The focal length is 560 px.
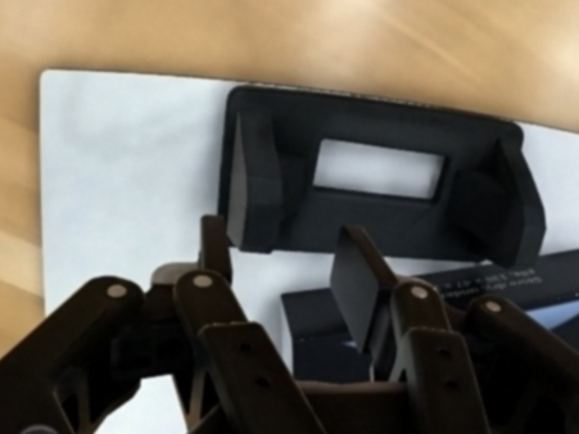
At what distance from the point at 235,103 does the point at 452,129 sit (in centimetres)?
9.3

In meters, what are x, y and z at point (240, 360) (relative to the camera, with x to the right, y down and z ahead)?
(-0.008, 0.024, 0.090)

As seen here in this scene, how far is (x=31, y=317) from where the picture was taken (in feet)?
0.825

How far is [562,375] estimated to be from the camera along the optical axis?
0.352ft

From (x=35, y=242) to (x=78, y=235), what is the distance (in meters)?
0.024

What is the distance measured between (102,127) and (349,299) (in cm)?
12.5

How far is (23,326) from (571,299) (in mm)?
271

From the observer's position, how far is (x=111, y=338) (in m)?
0.102

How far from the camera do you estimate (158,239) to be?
24.0 centimetres

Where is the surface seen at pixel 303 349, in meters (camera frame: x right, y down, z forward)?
(0.007, 0.055, 0.230)

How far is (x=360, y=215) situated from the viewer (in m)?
0.240

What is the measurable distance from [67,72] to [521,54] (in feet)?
0.657

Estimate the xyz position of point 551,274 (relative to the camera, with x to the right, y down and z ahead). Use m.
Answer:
(0.133, 0.027, 0.261)

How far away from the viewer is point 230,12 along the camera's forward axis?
0.691 feet

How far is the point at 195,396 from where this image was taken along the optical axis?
10.3 cm

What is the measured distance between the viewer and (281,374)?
88 mm

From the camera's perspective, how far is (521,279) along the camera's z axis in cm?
25.9
